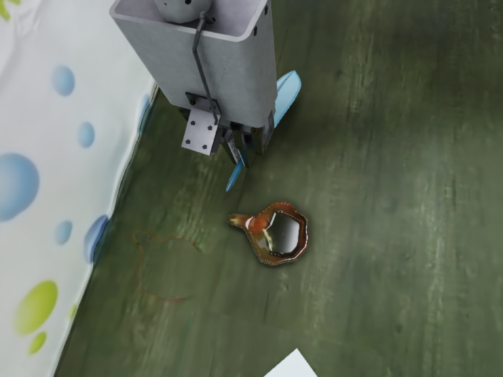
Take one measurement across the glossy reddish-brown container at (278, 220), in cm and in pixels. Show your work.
Real span ≈ 7.0 cm
Opposite edges: (264, 208), (280, 263)
Span in pixels = √((280 − 264)² + (263 − 208)²) = 57 px
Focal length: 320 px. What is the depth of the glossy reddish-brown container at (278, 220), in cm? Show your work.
Distance from the camera = focal length × real span / span in pixels = 320 × 7.0 / 57 = 39.3 cm
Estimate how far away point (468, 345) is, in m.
0.335
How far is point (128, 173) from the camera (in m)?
0.468
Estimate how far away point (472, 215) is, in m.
0.376
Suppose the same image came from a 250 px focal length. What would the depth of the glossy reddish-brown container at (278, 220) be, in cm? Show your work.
Distance from the camera = focal length × real span / span in pixels = 250 × 7.0 / 57 = 30.7 cm
